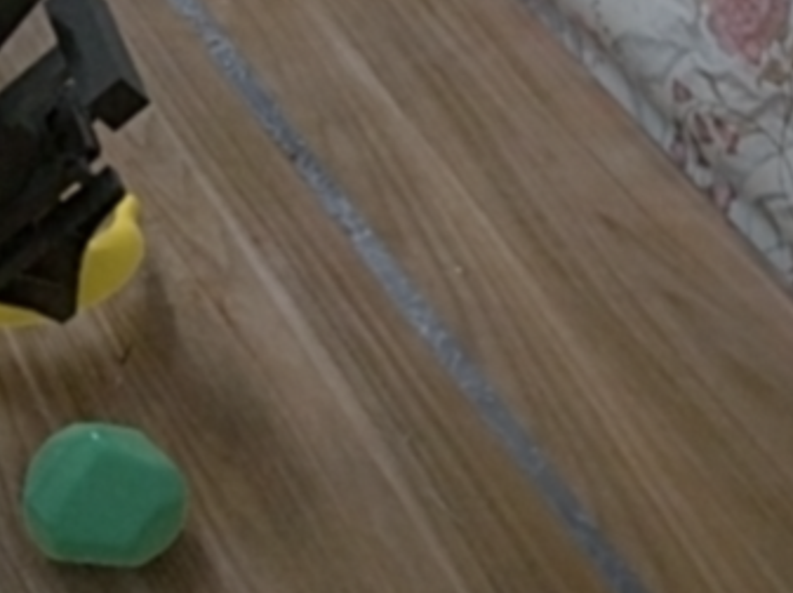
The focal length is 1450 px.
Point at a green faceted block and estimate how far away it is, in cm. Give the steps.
Position in the image: (116, 485)
Opposite edges: (23, 494), (185, 494)
Size in pixels = 185 - 23 = 162 px
Actual size ≈ 8.5 cm
Depth = focal length * actual size / size in pixels = 1450 * 8.5 / 162 = 76.1 cm
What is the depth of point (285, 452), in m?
0.87
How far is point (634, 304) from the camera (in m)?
0.98
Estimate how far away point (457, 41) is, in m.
1.16
